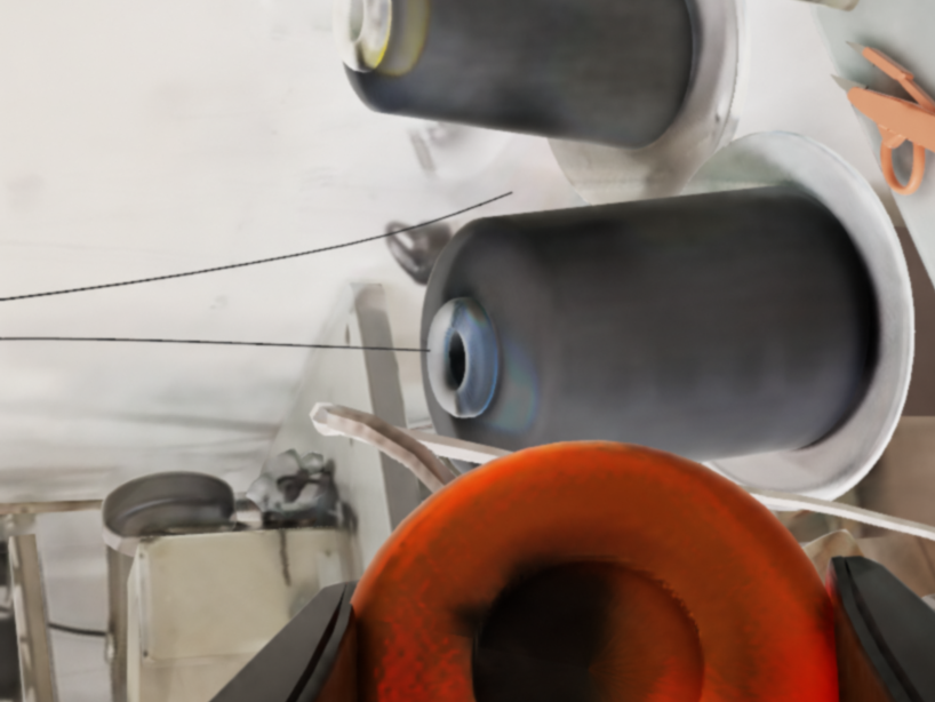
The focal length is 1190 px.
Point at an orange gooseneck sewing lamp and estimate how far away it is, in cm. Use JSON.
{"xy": [617, 597], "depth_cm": 9.1}
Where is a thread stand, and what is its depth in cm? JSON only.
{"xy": [709, 138], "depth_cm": 46.5}
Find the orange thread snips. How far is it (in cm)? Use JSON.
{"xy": [892, 119], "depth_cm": 59.5}
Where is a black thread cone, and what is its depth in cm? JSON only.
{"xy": [445, 33], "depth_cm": 38.5}
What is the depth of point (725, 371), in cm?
34.8
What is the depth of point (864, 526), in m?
1.526
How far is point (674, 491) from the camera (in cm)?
9.4
